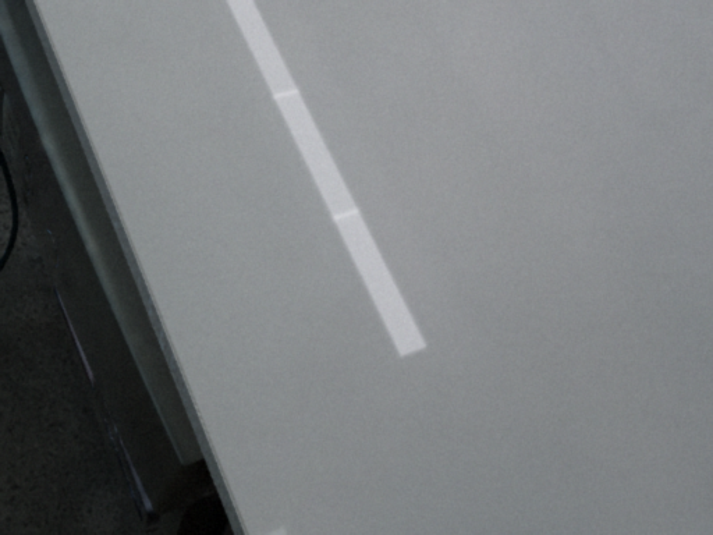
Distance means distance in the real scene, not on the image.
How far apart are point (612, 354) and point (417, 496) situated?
0.377 feet

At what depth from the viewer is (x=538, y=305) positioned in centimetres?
40.1

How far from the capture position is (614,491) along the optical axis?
37.0 centimetres

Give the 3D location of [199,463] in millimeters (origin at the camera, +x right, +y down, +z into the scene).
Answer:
(-70, 87, 395)

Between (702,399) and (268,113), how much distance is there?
0.238 metres

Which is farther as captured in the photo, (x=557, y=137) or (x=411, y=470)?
(x=557, y=137)

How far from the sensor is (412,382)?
37.2 cm

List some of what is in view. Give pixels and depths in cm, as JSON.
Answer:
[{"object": "cord", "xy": [16, 230], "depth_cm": 117.8}]

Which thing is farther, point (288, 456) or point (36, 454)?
point (36, 454)

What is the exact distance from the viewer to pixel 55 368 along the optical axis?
120.7 cm

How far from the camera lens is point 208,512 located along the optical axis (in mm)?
518

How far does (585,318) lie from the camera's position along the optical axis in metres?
0.404

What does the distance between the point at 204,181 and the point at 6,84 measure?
0.515 ft

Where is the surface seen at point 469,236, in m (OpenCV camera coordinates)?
(0.053, -0.015, 0.410)

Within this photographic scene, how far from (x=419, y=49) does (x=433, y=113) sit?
4.0 centimetres

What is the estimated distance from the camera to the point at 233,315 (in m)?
0.368

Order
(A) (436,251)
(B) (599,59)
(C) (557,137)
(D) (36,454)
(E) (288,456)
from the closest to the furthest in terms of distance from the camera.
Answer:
1. (E) (288,456)
2. (A) (436,251)
3. (C) (557,137)
4. (B) (599,59)
5. (D) (36,454)

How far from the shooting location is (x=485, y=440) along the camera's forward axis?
0.367 m
